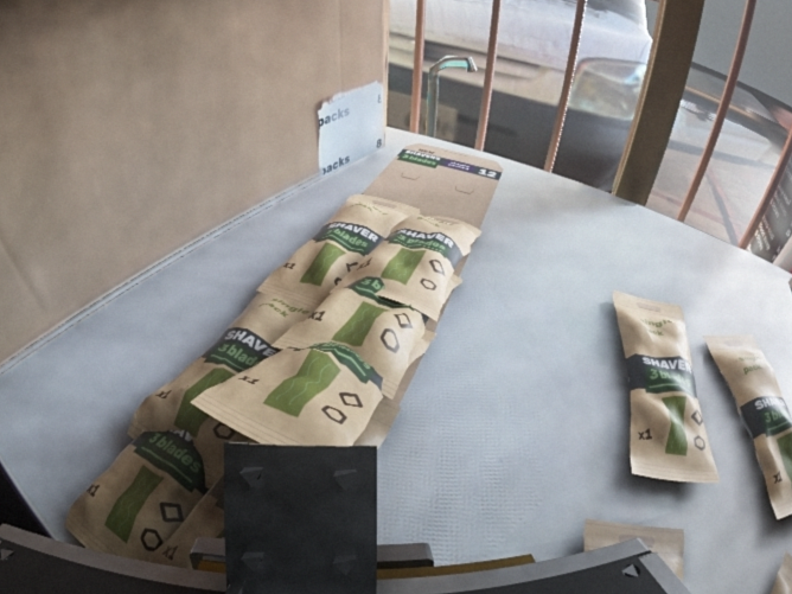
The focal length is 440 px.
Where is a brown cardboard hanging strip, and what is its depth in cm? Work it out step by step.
Location: (417, 181)
Edges: (383, 169), (493, 196)
Span in pixels = √((493 - 383)² + (196 - 169)²) = 113 px
Physical span ≈ 11.4 cm
Distance from the camera = focal length × physical span / span in pixels = 440 × 11.4 / 113 = 44.4 cm
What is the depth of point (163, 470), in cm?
18.6
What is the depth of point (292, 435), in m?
0.155
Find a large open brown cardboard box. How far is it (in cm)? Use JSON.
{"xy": [39, 140], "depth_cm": 21.0}
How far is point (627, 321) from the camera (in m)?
0.261
